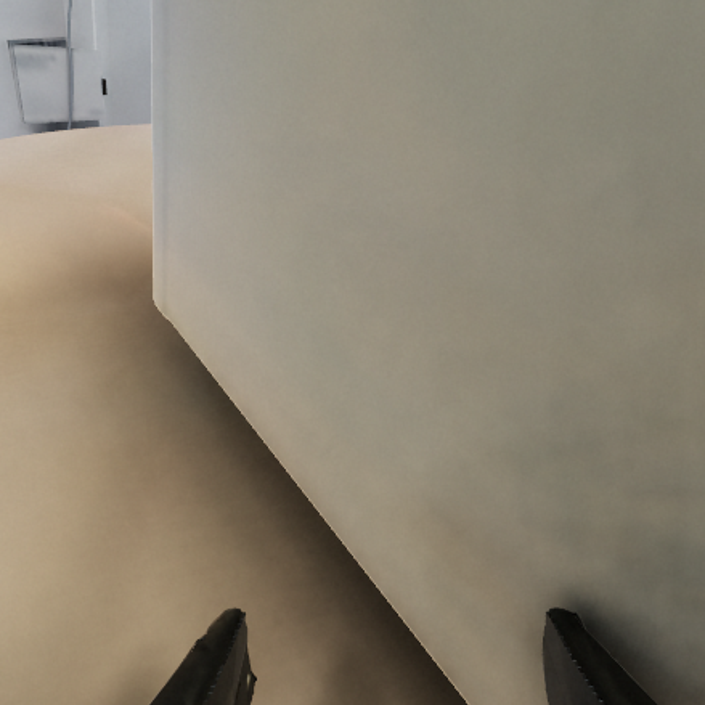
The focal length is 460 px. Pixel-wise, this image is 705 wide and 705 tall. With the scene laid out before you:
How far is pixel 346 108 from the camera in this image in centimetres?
9.3

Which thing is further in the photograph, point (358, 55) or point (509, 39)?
point (358, 55)

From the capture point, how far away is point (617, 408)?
0.229ft

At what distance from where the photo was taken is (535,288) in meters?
0.073

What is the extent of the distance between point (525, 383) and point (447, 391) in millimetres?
18

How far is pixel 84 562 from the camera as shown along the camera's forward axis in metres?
0.155

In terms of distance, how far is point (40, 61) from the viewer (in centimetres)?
115.3

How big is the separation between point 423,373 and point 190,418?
13.8 centimetres

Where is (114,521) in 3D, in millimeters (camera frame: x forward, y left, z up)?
(166, 79, -55)

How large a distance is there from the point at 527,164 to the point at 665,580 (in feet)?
0.220

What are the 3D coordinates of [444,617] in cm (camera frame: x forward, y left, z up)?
(11.7, -2.2, -6.2)

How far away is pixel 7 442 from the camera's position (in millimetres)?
181

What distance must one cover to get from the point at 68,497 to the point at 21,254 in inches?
7.10

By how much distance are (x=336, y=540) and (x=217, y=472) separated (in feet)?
0.172

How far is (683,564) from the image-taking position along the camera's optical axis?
0.070 metres

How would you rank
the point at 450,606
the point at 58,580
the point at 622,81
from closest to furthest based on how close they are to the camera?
1. the point at 622,81
2. the point at 450,606
3. the point at 58,580

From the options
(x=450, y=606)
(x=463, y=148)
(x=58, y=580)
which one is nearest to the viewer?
(x=463, y=148)

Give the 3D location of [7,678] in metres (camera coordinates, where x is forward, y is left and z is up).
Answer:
(0.131, 0.086, -0.080)

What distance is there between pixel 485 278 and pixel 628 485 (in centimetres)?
3.9

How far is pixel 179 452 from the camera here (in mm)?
192

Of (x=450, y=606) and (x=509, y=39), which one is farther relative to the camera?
(x=450, y=606)

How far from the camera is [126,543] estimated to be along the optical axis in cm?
16.1
